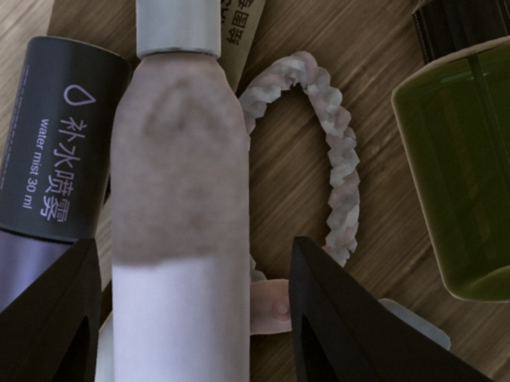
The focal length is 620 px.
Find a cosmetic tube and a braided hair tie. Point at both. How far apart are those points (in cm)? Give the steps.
Cosmetic tube: pixel (186, 302), depth ≈ 14.6 cm
Braided hair tie: pixel (323, 104), depth ≈ 16.5 cm
Offset across the image ≈ 6.1 cm
Depth offset = 16.5 - 14.6 = 1.9 cm
Straight-line distance = √(offset across the image² + depth offset²) = √(6.1² + 1.9²) = 6.4 cm
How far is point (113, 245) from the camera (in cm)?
14.6
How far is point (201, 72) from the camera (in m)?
0.14
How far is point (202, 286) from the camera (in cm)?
14.6
